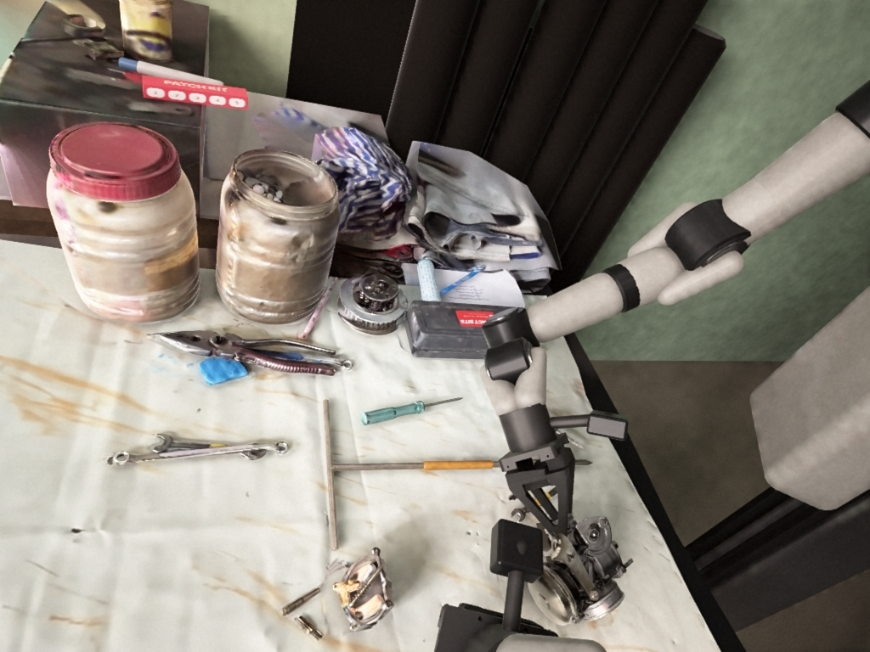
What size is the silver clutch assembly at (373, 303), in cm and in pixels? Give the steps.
Physical size ≈ 10.1 cm
Opposite edges: (340, 294), (405, 313)
Size in pixels = √((405 − 340)² + (313 − 294)²) = 68 px
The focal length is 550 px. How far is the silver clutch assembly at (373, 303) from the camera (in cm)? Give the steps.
Distance = focal length × physical size / size in pixels = 550 × 10.1 / 68 = 81.7 cm
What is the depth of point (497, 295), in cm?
94.5
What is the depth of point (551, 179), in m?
1.350
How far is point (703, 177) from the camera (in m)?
1.632
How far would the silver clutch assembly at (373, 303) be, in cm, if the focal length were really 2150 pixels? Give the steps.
Distance = focal length × physical size / size in pixels = 2150 × 10.1 / 68 = 319.3 cm
